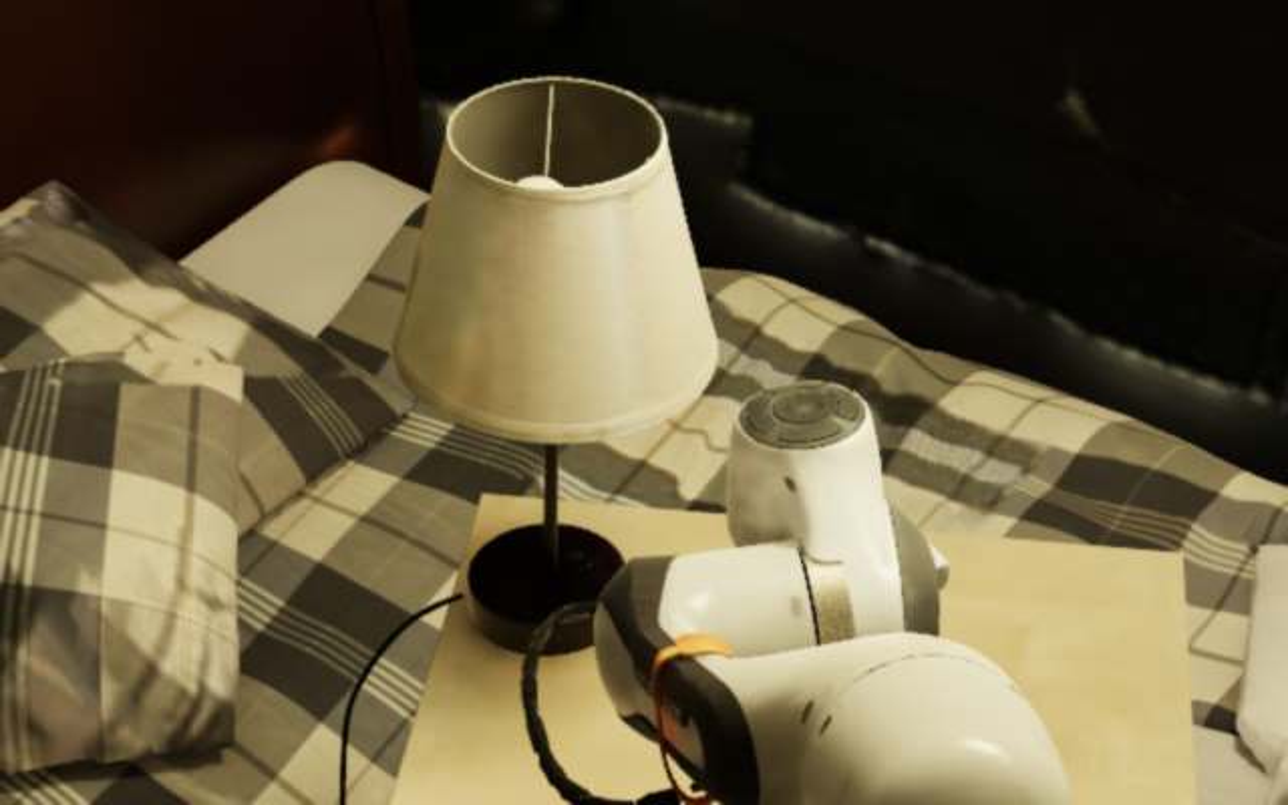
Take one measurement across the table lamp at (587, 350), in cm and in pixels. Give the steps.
Actual span ≈ 20.9 cm
Edge pixels: (412, 393), (711, 320)
Span in the image = √((711 - 412)² + (393 - 320)²) = 308 px
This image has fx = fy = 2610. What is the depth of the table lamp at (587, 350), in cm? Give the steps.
Depth = focal length × actual span / span in the image = 2610 × 20.9 / 308 = 177.1 cm
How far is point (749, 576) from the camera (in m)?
1.361
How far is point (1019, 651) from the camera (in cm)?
191.7
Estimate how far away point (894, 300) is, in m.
3.553
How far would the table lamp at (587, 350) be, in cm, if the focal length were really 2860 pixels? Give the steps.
Depth = focal length × actual span / span in the image = 2860 × 20.9 / 308 = 194.1 cm
